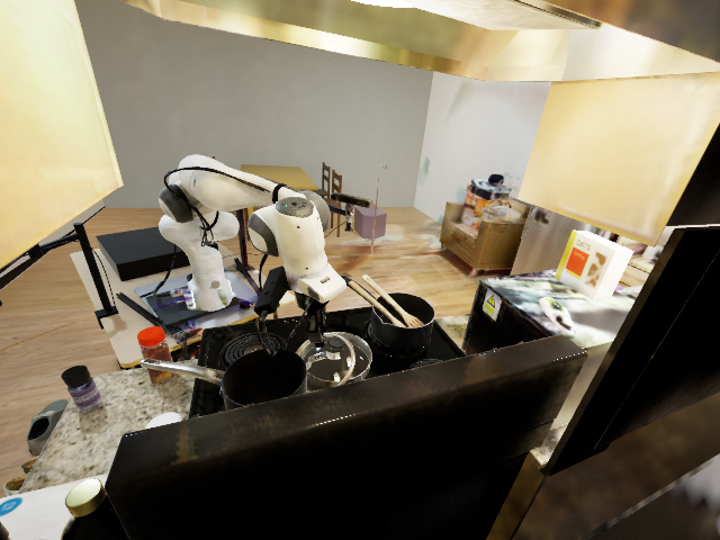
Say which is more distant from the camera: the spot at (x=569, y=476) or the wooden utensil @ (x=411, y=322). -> The spot at (x=569, y=476), it's more distant.
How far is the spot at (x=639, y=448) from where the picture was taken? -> Around 154.8 centimetres.
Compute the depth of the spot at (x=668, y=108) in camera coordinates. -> Looks like 42.9 centimetres.
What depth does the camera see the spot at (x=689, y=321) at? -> I'd say 59.4 centimetres.
